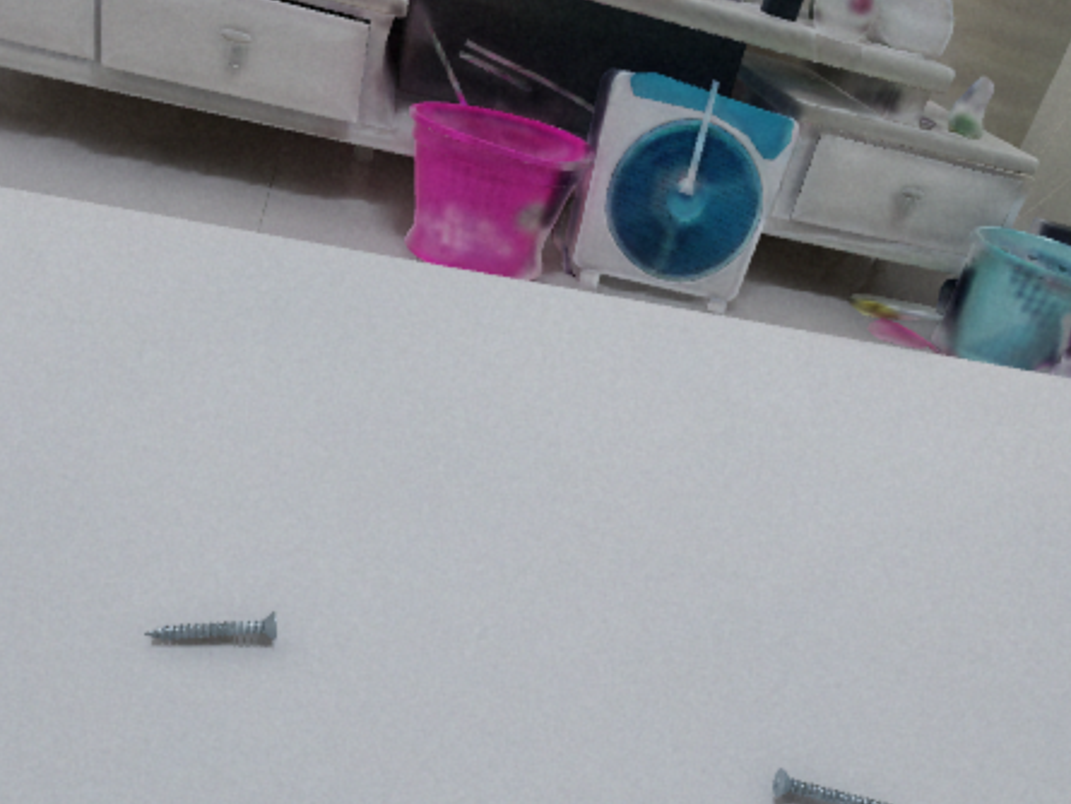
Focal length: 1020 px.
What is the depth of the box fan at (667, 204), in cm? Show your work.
Actual span ≈ 33.5 cm
Opposite edges: (642, 284), (705, 89)
Span in pixels = sqrt((705 - 642)^2 + (284 - 89)^2) = 205 px
Depth = focal length * actual span / span in pixels = 1020 * 33.5 / 205 = 166.7 cm
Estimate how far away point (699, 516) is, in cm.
34.1
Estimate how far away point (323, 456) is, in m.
0.312
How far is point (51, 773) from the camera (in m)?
0.195
